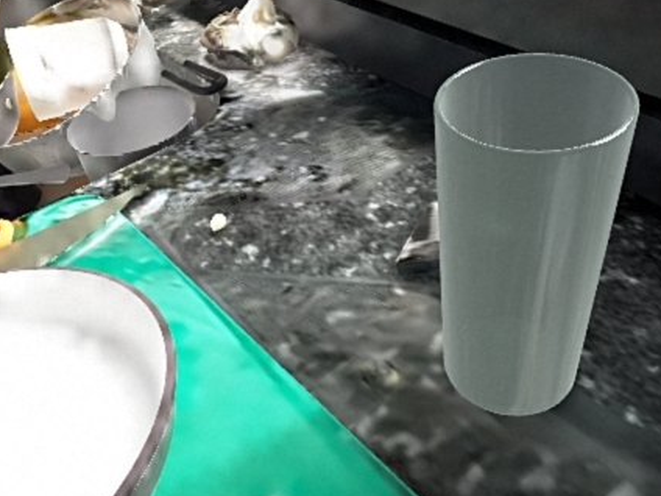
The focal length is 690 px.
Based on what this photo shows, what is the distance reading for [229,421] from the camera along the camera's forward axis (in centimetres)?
32.2

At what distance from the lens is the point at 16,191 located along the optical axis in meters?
0.68

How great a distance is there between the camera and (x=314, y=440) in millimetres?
311

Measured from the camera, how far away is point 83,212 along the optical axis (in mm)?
456

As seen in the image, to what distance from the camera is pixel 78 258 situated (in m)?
0.42

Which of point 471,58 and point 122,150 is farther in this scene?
point 122,150

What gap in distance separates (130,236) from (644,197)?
0.32 meters

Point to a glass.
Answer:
[513, 294]

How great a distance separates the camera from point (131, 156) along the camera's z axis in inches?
21.18

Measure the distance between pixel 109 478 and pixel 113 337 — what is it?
0.242 feet

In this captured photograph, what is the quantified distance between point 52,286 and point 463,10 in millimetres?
343

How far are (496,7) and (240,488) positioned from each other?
35.0cm

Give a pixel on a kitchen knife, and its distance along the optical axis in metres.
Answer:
(22,251), 0.428 metres

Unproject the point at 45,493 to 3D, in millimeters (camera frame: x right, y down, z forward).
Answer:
(-102, 88, 242)

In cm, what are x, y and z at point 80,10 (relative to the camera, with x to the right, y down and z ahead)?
(-27.3, -25.9, 72.5)

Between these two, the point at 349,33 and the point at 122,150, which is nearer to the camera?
the point at 349,33

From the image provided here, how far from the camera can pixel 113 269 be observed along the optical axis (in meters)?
0.41

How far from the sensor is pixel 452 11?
1.644 feet
